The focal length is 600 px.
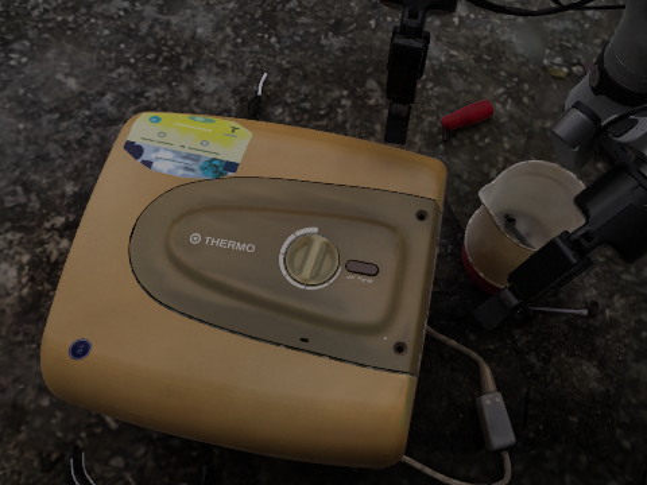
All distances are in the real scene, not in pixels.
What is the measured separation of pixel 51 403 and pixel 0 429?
7.7cm

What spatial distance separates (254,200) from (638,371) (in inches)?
25.41

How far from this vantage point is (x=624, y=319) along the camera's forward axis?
91.0 centimetres

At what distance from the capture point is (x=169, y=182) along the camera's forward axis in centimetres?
64.2

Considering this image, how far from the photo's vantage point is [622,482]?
0.828 meters

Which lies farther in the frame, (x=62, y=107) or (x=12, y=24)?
(x=12, y=24)

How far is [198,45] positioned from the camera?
1144 mm

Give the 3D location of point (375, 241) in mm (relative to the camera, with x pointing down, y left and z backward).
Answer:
(-1, -52, -599)

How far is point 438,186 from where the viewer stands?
0.631 metres

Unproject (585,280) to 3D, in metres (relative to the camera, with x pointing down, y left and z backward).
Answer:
(0.061, -0.416, -0.937)

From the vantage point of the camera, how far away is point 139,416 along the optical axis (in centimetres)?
59.7

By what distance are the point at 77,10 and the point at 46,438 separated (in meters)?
0.792

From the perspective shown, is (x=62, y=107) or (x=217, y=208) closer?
(x=217, y=208)

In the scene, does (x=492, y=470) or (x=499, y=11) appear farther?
(x=492, y=470)

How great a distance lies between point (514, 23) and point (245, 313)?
84.7cm

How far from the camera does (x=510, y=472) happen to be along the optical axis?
828 millimetres

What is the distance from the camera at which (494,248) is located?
805 mm
